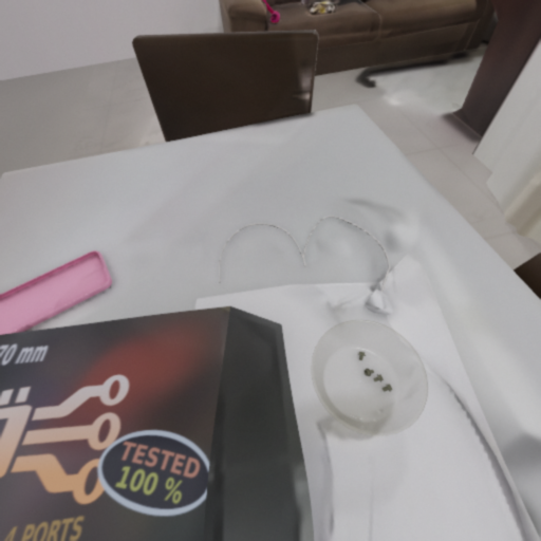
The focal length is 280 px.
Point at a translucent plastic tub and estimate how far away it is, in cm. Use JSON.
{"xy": [402, 372], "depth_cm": 26.3}
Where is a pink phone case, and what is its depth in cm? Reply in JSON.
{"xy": [44, 302], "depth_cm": 40.0}
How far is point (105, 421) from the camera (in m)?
0.206
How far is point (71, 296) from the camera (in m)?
0.403
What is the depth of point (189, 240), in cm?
45.0
